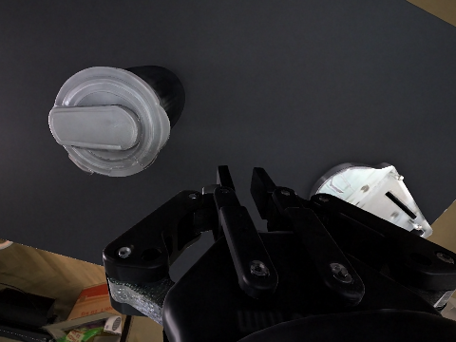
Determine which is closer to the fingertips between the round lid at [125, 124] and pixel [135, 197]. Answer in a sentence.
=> Looking at the round lid at [125, 124] and pixel [135, 197], the one closer to the robot's fingers is the round lid at [125, 124].
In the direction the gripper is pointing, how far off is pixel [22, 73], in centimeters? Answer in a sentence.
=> Along where the gripper points, the separation between its tips and pixel [22, 73] is 25.7 cm.
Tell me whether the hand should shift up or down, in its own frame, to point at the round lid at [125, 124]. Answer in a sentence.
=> To aim directly at the round lid at [125, 124], the end effector must shift, in its own frame, up.
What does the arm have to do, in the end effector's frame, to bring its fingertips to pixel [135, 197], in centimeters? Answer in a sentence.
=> The hand-frame displacement from the fingertips to pixel [135, 197] is 16.0 cm to the left, 16.4 cm down and 25.8 cm forward.
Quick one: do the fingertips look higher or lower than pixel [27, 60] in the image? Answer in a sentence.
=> In the image, the fingertips appear lower than pixel [27, 60].
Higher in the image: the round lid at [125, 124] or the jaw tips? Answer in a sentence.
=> In the image, the round lid at [125, 124] appears higher than the jaw tips.
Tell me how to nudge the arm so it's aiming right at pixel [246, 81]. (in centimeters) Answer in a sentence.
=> The end effector points straight at pixel [246, 81] after shifting 5.2 cm to the right and 6.1 cm up.
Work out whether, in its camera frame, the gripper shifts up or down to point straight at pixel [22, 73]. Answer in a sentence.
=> As shown by the wrist cam, the gripper reaches pixel [22, 73] in aim by moving up.
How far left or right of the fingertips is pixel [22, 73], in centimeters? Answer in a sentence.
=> The left-right offset of pixel [22, 73] with respect to the end effector is 32.3 cm to the left.
